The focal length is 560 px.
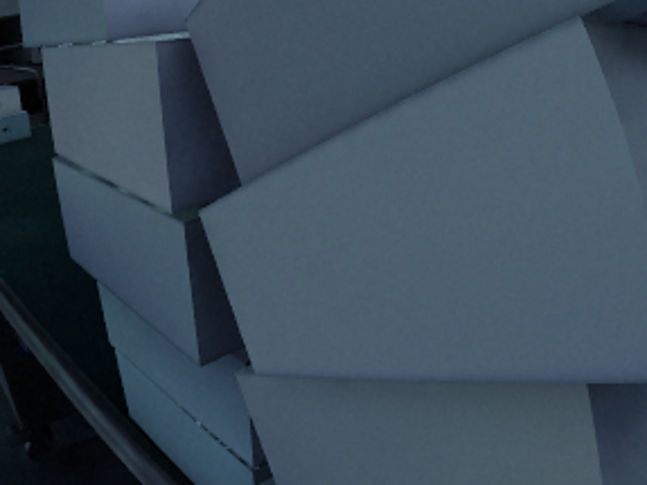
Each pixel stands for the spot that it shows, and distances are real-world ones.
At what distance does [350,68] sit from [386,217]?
19mm

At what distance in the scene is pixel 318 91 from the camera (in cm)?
7.5

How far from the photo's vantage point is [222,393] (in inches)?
5.21

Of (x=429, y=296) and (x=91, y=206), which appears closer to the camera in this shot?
(x=429, y=296)

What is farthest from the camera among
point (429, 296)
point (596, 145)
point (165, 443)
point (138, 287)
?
point (165, 443)

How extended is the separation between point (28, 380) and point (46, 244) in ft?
2.954

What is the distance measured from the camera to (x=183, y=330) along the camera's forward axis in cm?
11.8

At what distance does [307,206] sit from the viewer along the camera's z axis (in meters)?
0.080

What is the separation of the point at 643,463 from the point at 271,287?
0.209ft

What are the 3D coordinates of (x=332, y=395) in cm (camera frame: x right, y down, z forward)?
(0.2, 2.5, 9.1)

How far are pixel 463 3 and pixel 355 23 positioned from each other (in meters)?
0.016

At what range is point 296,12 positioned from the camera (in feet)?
0.240

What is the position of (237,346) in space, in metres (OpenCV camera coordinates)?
(-0.019, 0.023, 0.123)

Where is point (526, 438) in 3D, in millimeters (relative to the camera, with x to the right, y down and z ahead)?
(25, 23, 63)

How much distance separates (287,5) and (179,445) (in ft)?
0.460

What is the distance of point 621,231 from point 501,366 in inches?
0.86

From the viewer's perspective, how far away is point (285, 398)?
10.3 cm

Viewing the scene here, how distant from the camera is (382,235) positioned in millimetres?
70

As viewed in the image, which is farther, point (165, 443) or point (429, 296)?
point (165, 443)

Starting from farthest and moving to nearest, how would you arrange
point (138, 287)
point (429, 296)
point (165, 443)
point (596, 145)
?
point (165, 443) → point (138, 287) → point (429, 296) → point (596, 145)

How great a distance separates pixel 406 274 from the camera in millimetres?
68

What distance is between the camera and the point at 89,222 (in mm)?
145
